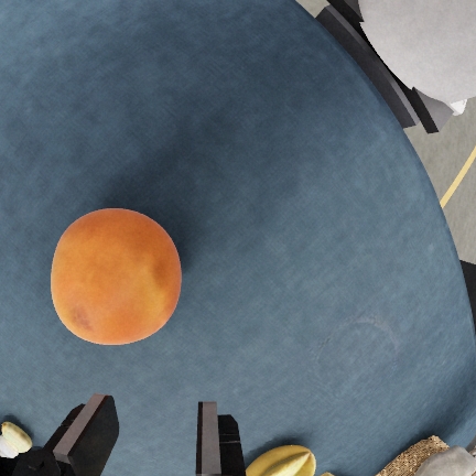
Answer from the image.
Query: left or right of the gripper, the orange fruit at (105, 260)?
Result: left
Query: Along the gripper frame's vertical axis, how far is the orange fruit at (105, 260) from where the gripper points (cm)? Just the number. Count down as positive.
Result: -5.9
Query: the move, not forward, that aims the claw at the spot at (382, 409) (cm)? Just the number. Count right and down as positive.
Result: 23.7, 14.2
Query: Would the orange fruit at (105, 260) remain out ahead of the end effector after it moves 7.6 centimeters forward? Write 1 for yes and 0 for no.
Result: 0
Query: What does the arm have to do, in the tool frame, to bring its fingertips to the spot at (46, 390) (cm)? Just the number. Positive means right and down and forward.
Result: -13.4, 7.2, 10.7
